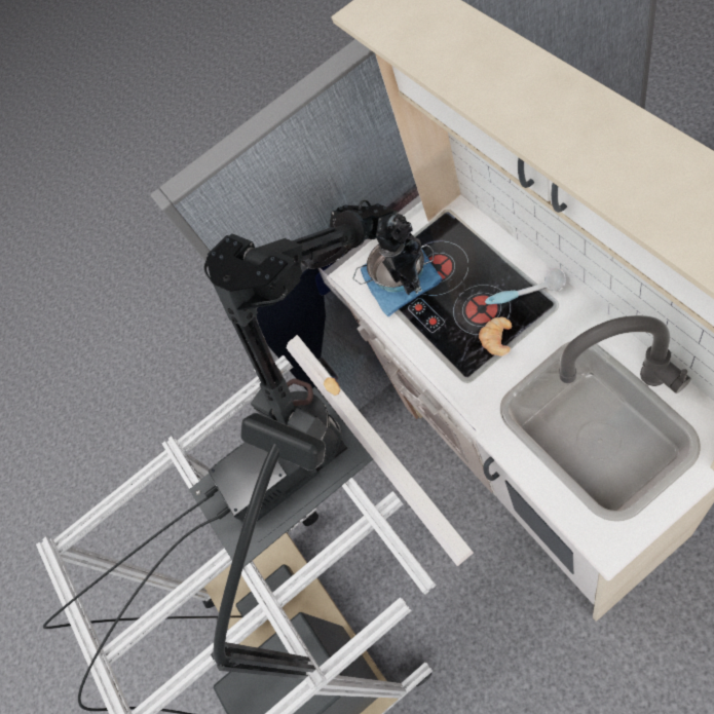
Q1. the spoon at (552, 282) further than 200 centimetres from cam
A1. no

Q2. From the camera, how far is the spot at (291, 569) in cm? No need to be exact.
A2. 157 centimetres

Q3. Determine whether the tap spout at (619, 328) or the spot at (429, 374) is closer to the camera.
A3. the tap spout at (619, 328)

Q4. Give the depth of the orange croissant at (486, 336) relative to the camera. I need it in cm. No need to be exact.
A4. 105 centimetres

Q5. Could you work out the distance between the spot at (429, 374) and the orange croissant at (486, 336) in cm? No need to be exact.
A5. 11 centimetres

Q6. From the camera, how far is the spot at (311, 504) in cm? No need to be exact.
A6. 104 centimetres

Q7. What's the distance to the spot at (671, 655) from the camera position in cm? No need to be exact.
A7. 138 centimetres

